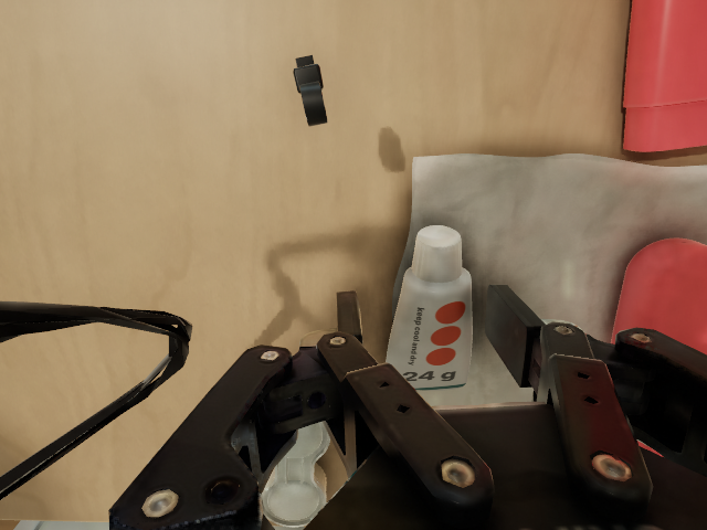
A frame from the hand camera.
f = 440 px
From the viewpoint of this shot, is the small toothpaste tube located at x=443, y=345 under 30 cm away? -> yes
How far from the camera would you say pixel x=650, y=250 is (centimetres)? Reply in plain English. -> In this image, the depth of pixel x=650, y=250 is roughly 16.8 cm.
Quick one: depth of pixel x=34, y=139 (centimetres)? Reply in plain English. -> By my estimate, pixel x=34, y=139 is 15.8 cm from the camera.
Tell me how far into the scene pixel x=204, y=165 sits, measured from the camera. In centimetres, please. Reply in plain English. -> The depth of pixel x=204, y=165 is 16.2 cm.
